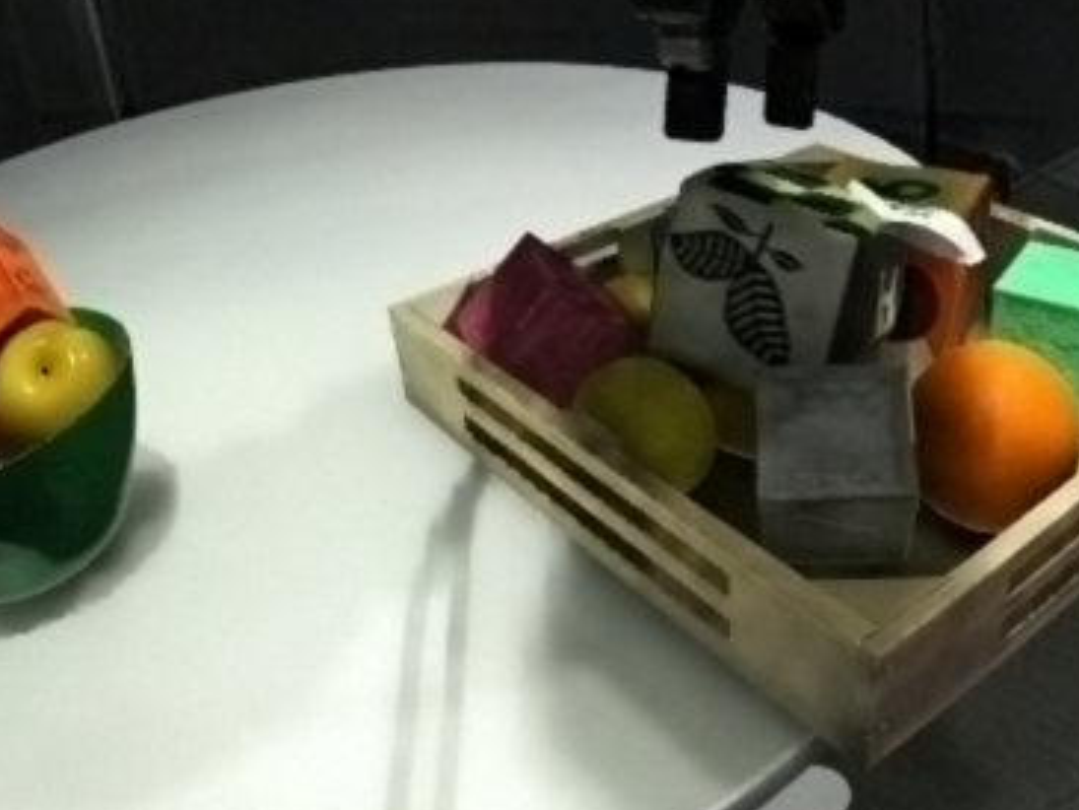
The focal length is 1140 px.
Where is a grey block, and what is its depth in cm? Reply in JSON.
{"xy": [805, 483], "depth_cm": 37.2}
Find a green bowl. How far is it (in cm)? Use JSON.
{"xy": [22, 506], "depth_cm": 39.3}
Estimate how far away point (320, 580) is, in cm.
43.8
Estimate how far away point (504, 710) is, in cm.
36.8
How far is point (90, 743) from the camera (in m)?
0.369
